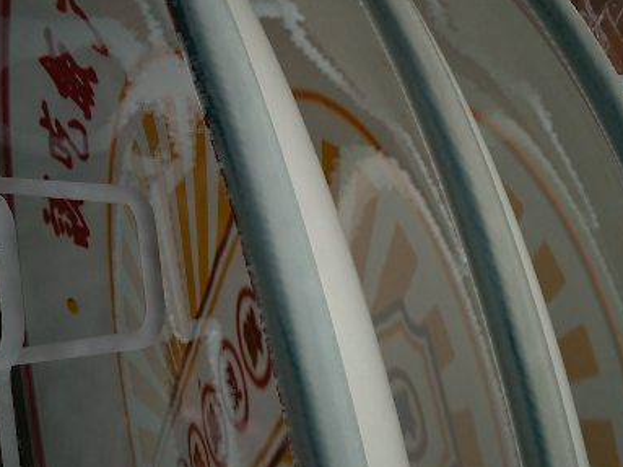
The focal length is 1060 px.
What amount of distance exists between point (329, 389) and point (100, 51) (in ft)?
0.406

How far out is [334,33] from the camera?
0.144 metres

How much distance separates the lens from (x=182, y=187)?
0.513 ft

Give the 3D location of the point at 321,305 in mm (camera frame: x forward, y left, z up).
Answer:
(68, -1, -5)

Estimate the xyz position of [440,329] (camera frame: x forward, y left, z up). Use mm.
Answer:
(135, -16, -12)

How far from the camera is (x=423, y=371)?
141 mm

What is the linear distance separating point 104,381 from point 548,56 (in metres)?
0.132

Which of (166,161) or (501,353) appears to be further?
(166,161)

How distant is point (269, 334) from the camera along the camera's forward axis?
6.7 centimetres

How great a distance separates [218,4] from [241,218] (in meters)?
0.018

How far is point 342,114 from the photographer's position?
0.155 meters

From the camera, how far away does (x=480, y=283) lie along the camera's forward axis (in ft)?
0.279

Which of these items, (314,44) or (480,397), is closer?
(480,397)

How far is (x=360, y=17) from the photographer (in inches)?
4.93

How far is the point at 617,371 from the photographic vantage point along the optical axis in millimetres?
143

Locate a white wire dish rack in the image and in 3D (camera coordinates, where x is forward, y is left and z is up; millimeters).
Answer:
(8,287), at (155, 44, -8)

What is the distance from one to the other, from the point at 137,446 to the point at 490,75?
10.8cm

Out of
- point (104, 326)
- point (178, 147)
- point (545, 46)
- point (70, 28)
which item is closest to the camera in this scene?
point (545, 46)
